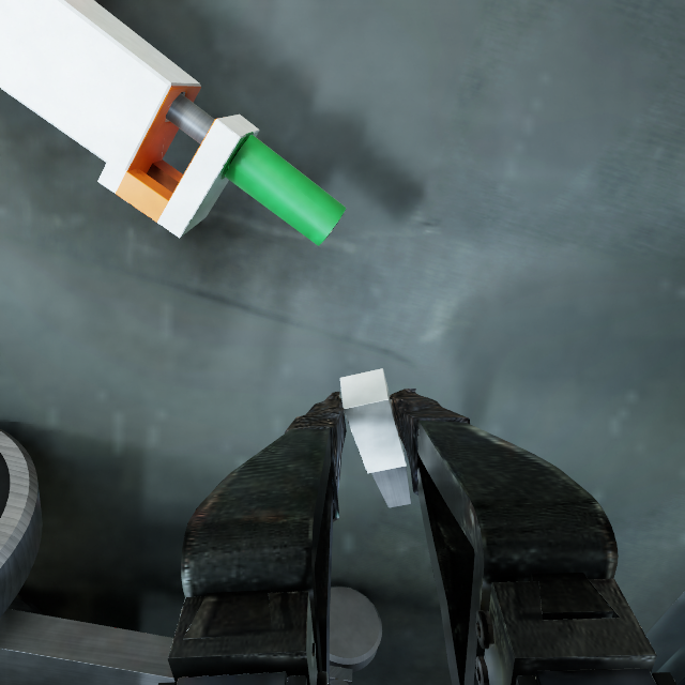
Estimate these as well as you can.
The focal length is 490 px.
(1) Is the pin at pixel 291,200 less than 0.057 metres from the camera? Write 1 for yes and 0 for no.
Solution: 0
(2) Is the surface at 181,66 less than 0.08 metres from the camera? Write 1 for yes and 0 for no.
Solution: 0
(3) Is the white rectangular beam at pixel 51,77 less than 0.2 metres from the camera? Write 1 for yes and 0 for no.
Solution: 1
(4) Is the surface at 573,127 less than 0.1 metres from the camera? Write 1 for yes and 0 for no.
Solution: 0
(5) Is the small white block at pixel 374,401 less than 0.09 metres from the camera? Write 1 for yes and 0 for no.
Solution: 0
